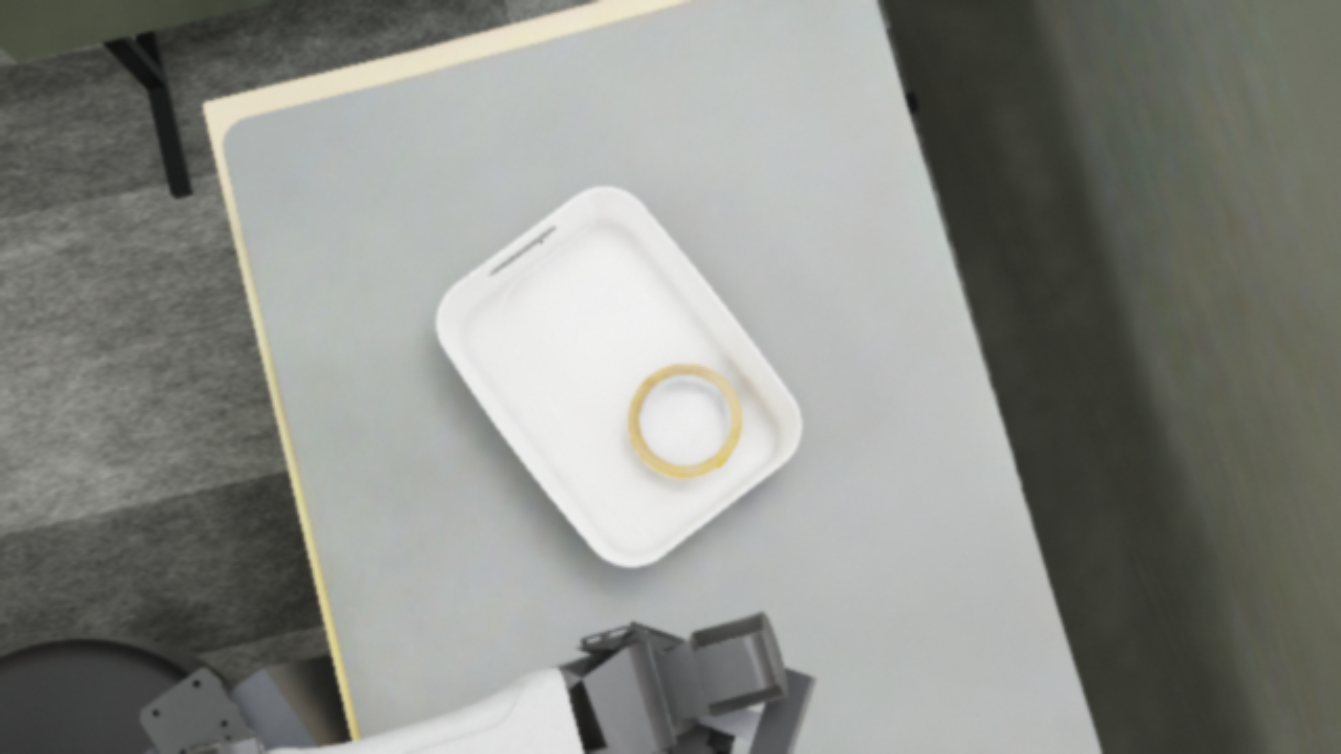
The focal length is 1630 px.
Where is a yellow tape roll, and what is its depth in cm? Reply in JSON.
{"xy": [671, 472], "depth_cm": 134.7}
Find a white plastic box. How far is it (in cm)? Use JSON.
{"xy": [594, 317], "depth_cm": 140.1}
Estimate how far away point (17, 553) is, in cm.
214.0
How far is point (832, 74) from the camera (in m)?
1.439
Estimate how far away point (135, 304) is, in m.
2.187
